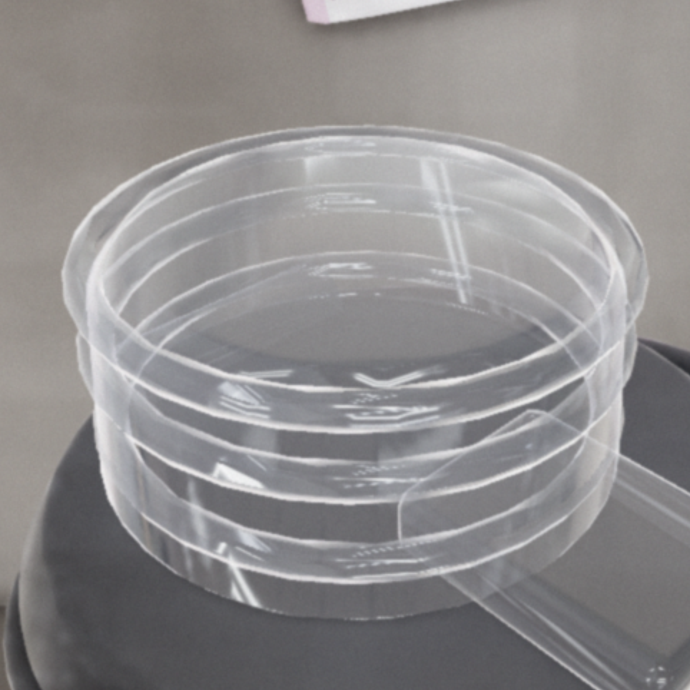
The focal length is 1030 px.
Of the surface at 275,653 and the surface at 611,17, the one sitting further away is the surface at 611,17.
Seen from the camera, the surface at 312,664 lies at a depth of 65 millimeters.
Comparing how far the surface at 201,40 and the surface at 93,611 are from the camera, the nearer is the surface at 93,611.
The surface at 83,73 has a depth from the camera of 247 millimeters.
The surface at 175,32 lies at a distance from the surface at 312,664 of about 200 millimeters.
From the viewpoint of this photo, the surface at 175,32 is 240 millimeters away.
